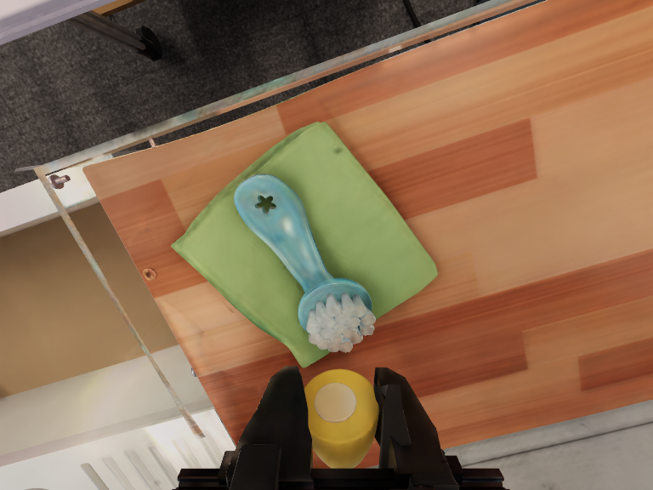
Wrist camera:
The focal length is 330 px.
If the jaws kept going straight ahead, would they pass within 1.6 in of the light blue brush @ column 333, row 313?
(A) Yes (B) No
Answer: (A)
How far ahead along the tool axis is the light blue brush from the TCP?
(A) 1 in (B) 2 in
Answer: (A)
